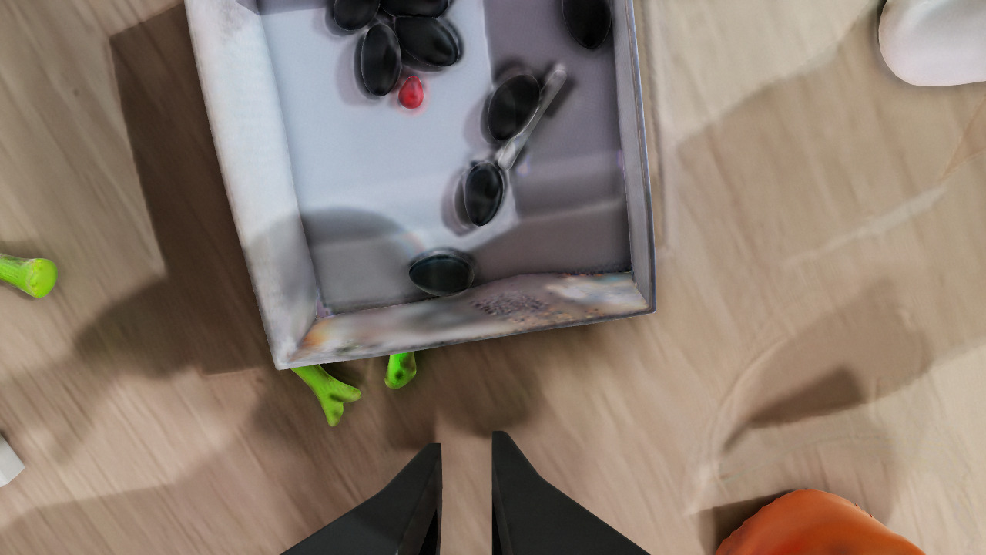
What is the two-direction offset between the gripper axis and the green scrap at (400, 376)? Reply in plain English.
Shift 0.6 inches left and 0.7 inches up.
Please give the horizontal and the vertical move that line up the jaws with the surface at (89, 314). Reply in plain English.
That's 3.2 inches left and 1.1 inches up.
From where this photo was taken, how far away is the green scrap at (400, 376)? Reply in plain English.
That's 6.9 inches.
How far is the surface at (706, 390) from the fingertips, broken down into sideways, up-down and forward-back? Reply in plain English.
2.1 inches right, 0.4 inches up and 0.5 inches forward, relative to the hand.
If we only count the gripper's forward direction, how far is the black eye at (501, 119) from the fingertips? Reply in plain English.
Approx. 0.5 inches.
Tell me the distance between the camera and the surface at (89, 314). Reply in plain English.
Approximately 7.0 inches.
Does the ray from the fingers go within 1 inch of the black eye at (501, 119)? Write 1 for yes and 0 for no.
0
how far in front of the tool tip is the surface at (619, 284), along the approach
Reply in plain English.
Approximately 0.3 inches.
